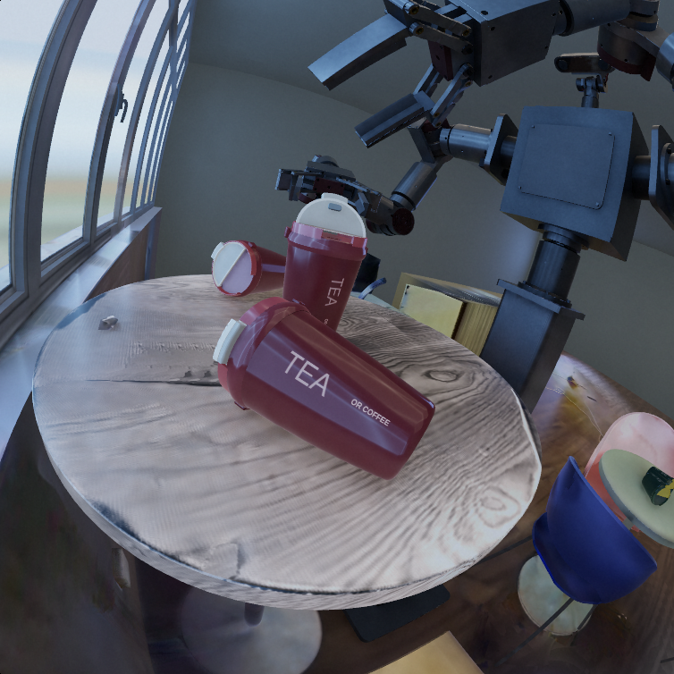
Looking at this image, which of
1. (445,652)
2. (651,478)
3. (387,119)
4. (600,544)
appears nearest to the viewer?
(387,119)

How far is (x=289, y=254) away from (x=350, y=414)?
0.207 m

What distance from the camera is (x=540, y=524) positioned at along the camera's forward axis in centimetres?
94.0

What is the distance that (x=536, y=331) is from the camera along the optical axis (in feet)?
1.872

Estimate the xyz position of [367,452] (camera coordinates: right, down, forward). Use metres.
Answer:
(0.018, 0.068, 0.185)

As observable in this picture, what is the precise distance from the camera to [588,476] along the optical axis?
125.0 centimetres

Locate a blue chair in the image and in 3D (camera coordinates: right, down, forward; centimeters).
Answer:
[564,541], at (69.1, 62.1, 69.2)

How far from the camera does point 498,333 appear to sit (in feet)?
2.146

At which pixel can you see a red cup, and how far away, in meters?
[364, 409], 0.185 meters

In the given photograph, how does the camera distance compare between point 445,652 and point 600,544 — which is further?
point 600,544

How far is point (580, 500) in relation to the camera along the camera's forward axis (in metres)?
0.658

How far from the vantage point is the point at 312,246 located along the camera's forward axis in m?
0.309

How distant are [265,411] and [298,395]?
32 mm

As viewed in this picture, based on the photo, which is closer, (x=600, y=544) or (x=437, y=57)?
(x=437, y=57)

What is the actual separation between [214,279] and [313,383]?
35.6cm

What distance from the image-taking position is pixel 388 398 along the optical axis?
189 millimetres

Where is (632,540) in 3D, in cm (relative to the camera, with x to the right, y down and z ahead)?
(75.8, 52.2, 47.8)

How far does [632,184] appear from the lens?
0.394 m

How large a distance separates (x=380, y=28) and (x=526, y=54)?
0.141m
